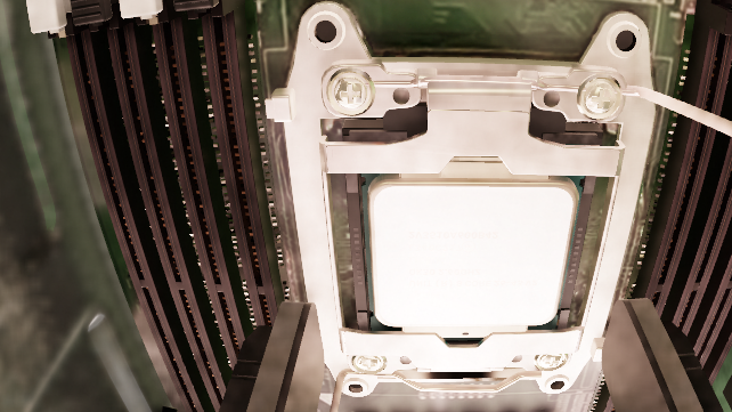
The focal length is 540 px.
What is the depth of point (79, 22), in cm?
7.5
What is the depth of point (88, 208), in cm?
11.4
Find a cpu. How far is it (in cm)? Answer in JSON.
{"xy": [509, 232], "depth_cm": 10.9}
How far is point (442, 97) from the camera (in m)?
0.095
